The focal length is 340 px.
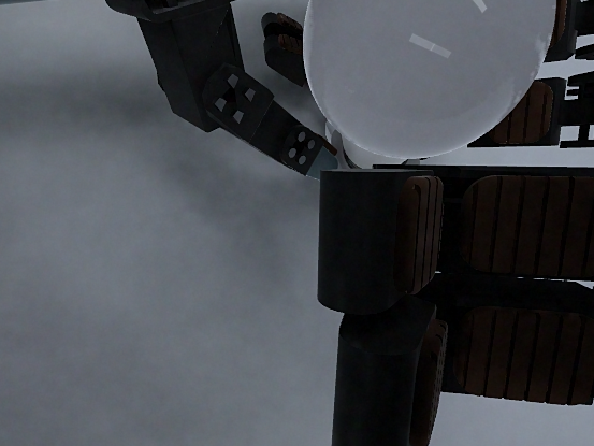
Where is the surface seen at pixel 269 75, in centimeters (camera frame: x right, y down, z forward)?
(-1.8, -9.7, 22.8)

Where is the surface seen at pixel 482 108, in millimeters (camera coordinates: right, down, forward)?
(41, -25, 75)

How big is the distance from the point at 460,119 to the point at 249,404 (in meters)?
0.172

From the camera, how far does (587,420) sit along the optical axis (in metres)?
0.170

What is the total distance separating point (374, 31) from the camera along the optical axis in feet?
0.228

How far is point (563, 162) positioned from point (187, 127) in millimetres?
230

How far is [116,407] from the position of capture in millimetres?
188

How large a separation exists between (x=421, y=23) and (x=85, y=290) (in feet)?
0.714

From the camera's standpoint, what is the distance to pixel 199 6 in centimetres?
9.0

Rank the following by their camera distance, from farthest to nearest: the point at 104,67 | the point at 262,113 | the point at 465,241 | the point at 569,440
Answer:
the point at 104,67 → the point at 569,440 → the point at 262,113 → the point at 465,241

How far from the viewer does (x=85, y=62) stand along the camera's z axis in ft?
0.790

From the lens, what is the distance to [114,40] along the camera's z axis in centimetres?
24.3

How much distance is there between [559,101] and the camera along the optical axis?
10.2 cm

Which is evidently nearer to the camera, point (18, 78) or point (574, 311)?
point (574, 311)

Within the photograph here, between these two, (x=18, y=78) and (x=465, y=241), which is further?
(x=18, y=78)

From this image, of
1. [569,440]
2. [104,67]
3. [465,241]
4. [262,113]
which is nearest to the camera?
[465,241]

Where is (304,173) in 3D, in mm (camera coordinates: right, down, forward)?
(3, -21, 145)

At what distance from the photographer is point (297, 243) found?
0.201m

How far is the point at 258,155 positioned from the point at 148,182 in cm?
7.1

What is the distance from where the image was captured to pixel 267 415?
7.16 inches

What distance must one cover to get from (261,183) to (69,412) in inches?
6.53

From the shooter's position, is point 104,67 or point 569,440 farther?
point 104,67

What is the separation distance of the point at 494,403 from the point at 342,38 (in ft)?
0.623
